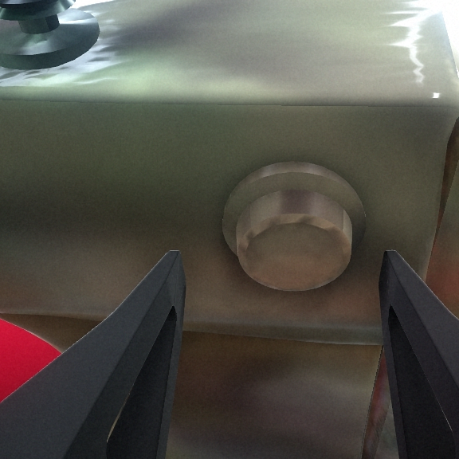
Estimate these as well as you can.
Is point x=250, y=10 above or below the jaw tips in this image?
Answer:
above
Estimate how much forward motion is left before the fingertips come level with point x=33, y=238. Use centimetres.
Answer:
1.2 cm
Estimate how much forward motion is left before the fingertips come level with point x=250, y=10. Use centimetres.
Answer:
5.5 cm
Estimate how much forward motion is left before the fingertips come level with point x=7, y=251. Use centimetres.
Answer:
1.3 cm
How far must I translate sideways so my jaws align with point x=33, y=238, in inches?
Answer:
left: 2.9 in
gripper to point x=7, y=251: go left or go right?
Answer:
left
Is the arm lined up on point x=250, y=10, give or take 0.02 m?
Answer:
nope
